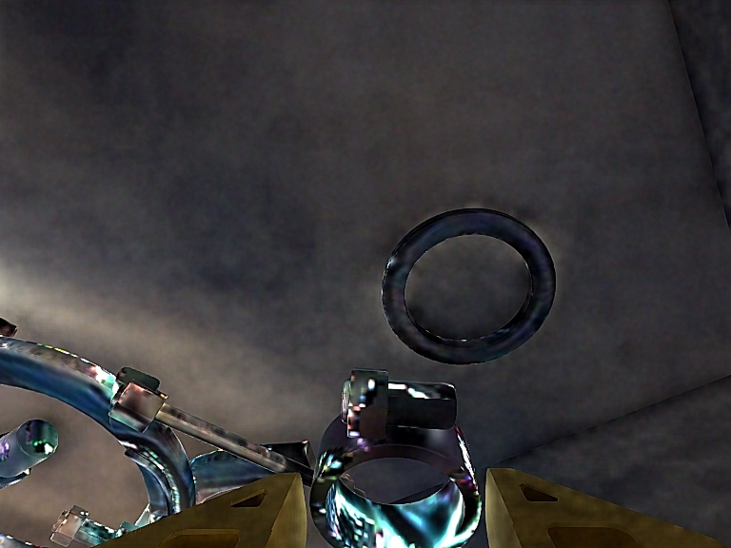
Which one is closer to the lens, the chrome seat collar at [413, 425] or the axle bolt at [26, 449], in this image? The chrome seat collar
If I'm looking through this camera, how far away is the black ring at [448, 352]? 13.7 centimetres
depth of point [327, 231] 12.7 centimetres
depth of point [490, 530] 8.6 centimetres
